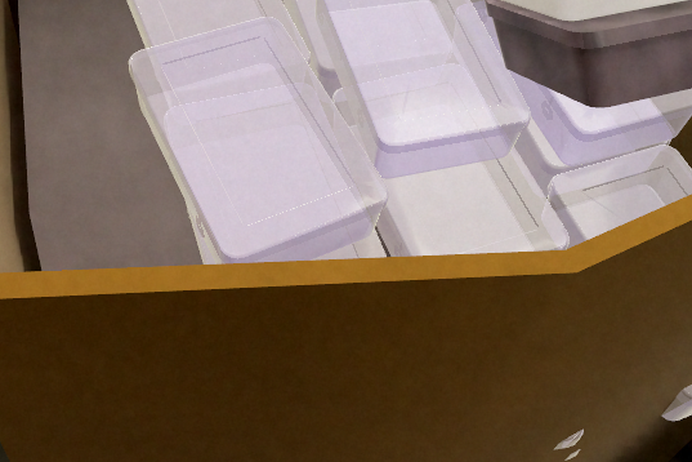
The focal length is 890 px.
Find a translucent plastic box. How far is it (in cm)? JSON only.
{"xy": [237, 187], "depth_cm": 48.4}
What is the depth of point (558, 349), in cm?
28.4
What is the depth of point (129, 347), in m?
0.236
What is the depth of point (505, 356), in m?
0.270
